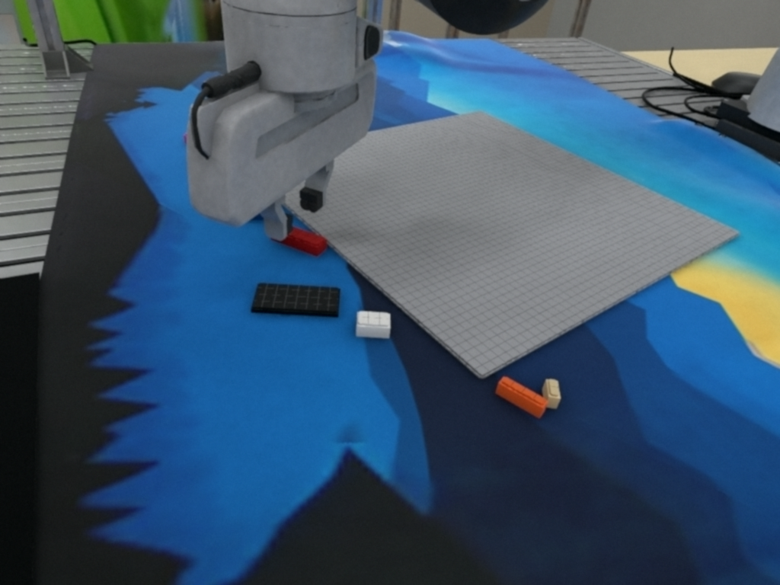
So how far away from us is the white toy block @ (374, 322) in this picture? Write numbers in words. three hundred eighty-nine millimetres
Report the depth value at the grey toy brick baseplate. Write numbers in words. four hundred fifty-four millimetres
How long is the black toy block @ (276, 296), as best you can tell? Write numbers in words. sixty-four millimetres
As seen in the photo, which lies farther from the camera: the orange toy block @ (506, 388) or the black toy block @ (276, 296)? the black toy block
